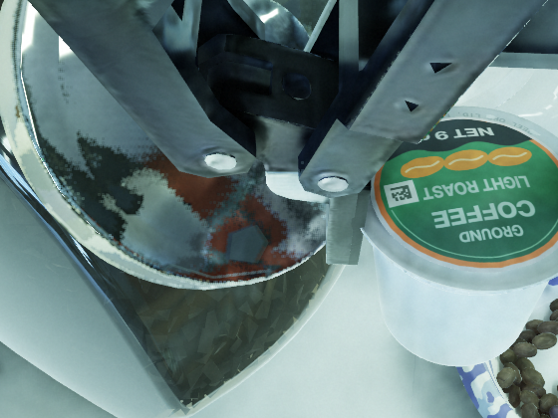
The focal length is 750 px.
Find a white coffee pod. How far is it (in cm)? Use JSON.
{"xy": [458, 217], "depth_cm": 14.6}
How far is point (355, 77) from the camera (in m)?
0.102
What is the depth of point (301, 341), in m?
0.360
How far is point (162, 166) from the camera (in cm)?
22.1
